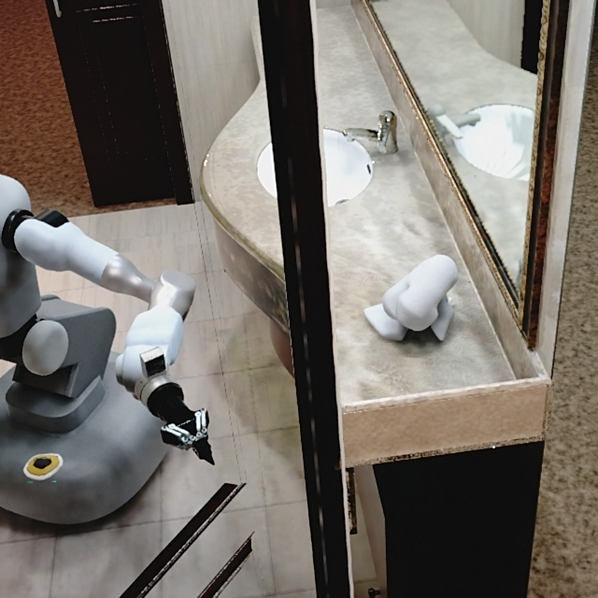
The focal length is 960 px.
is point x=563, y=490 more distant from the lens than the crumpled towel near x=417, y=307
Yes
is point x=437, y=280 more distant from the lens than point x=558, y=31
Yes
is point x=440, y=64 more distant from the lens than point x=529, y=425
Yes
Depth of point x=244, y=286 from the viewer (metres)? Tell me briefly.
Maybe 2.65 metres.
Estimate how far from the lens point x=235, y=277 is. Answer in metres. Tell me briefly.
About 2.69 metres.
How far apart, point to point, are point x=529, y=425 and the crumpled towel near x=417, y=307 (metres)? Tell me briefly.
I get 0.33 metres.
